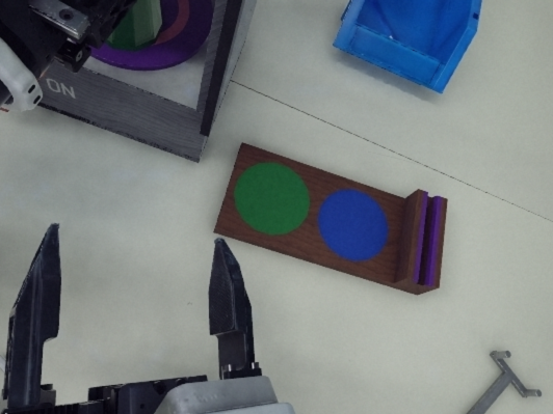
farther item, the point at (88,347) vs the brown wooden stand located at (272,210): The brown wooden stand located at (272,210)
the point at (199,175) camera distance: 407 mm
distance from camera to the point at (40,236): 358 mm
